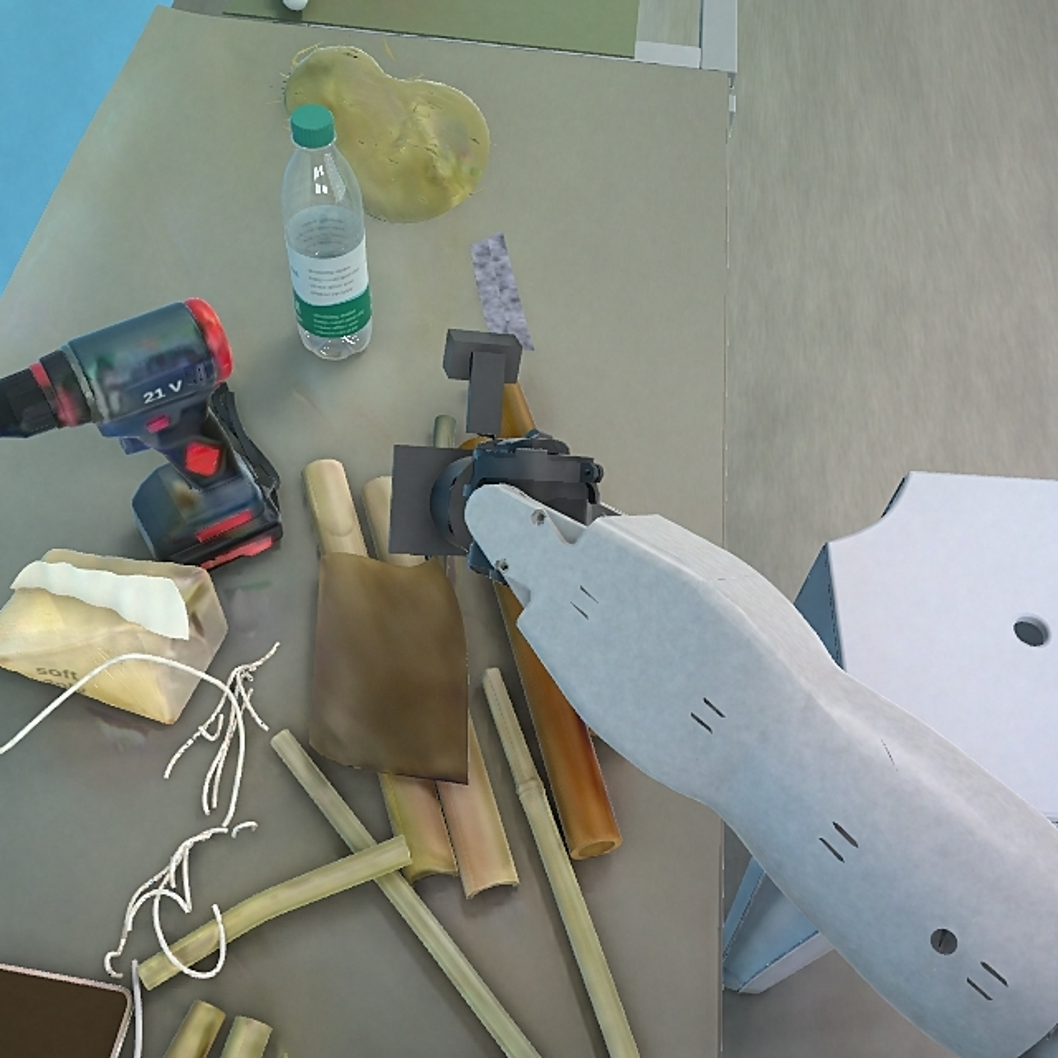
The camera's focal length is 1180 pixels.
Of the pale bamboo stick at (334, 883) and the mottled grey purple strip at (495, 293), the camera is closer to the pale bamboo stick.
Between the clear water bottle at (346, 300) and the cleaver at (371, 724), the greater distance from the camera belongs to the clear water bottle.
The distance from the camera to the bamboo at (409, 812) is 0.757 m.
